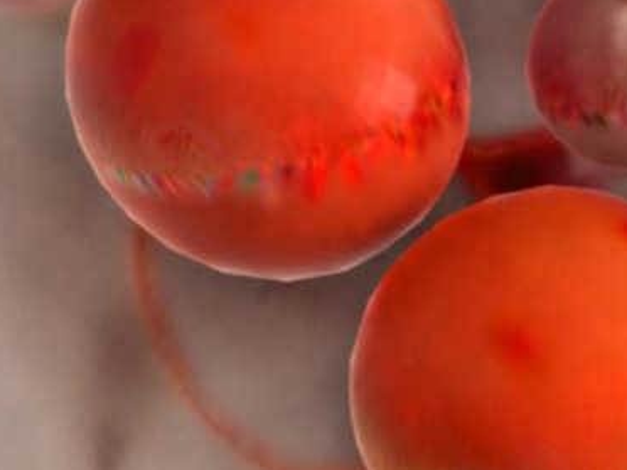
camera-to-spot at pixel 189,115 distance: 4.4 in
camera-to-tomato @ 246,66 distance: 4.3 in
camera-to-spot at pixel 289,267 distance: 4.8 in
camera-to-spot at pixel 19,388 distance: 5.6 in
camera-to-spot at pixel 214,167 distance: 4.4 in
camera-to-spot at pixel 63,81 distance: 6.3 in
